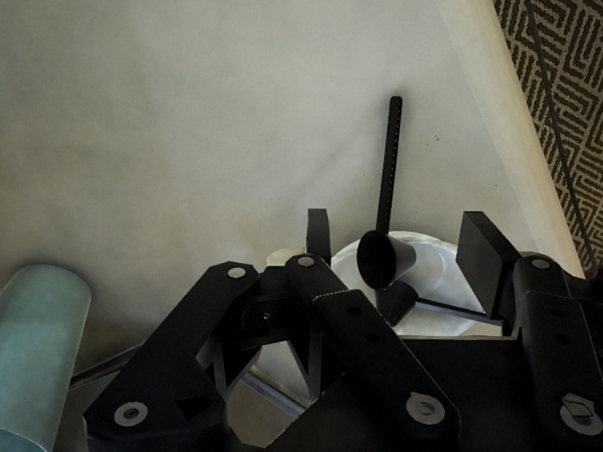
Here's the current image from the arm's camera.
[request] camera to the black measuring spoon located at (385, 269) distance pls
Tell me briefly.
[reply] Approximately 29.3cm.
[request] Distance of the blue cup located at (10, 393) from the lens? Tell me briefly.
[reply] Estimated at 28.0cm.
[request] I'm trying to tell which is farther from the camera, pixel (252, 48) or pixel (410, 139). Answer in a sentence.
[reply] Pixel (410, 139) is deeper.
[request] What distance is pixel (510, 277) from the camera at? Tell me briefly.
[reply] Approximately 13.3cm.
